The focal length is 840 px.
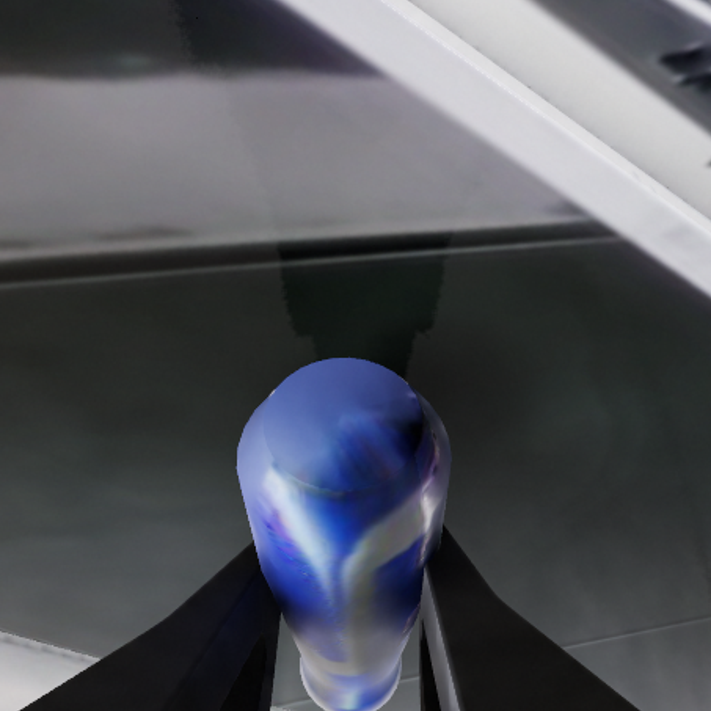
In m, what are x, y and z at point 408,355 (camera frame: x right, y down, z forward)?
(0.009, 0.000, 0.138)

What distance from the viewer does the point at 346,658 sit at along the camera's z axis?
12.4 centimetres

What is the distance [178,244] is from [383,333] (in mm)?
35

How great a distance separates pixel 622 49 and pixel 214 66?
2.06 inches

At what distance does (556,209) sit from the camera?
0.377ft

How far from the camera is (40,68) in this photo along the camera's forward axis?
103mm

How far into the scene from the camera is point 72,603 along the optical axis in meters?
0.205

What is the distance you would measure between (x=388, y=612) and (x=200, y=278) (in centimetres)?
5.5

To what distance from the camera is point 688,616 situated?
201 mm

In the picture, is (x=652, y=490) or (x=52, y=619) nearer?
(x=652, y=490)

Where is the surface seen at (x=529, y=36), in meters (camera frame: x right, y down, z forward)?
(0.022, -0.041, 0.105)

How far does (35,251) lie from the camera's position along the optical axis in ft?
0.409

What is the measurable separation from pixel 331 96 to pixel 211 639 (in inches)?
2.57

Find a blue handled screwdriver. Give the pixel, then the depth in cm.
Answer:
(372, 495), 9.1 cm

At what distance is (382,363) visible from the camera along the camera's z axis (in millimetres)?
139

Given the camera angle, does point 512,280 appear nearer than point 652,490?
Yes

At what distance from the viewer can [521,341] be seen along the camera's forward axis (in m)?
0.134

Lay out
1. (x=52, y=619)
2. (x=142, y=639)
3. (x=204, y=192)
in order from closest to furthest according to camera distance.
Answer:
(x=142, y=639), (x=204, y=192), (x=52, y=619)
